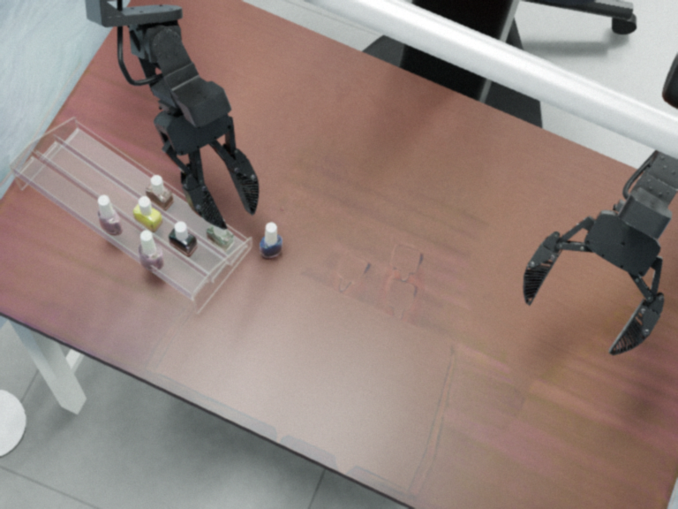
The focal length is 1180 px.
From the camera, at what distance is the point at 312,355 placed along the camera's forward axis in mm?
1609

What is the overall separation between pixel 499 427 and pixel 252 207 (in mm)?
443

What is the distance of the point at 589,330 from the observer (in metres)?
1.646

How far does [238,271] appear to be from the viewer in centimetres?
165.0

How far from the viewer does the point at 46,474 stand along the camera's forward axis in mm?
2261

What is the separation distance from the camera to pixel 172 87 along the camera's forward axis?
1390 mm

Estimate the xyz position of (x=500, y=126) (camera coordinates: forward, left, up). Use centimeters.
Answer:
(176.2, -24.1, 19.1)

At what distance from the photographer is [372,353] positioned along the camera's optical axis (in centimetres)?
161.5

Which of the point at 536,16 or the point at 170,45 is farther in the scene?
the point at 536,16

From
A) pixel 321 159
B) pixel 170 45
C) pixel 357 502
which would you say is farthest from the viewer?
pixel 357 502

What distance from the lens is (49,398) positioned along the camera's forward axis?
2318mm

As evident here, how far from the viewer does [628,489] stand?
5.129 feet

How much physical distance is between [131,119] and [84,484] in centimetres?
84.7

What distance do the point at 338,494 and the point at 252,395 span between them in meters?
0.757

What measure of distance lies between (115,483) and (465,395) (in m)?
0.928

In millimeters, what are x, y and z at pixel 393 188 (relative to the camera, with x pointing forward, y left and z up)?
(1713, -79, 95)

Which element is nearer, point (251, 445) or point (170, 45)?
point (170, 45)
